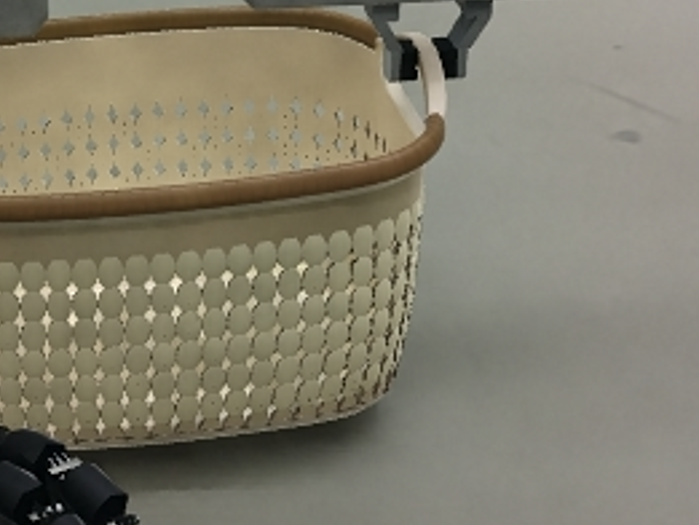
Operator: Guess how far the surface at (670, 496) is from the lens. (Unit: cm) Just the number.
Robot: 157
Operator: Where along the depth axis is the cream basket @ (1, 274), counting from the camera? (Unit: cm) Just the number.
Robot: 150
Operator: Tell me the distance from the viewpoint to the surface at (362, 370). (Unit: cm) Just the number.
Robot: 164
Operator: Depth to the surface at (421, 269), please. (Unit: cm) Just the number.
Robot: 178
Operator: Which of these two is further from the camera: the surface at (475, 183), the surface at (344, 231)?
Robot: surface at (475, 183)
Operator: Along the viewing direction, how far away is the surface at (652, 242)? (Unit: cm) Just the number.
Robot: 182
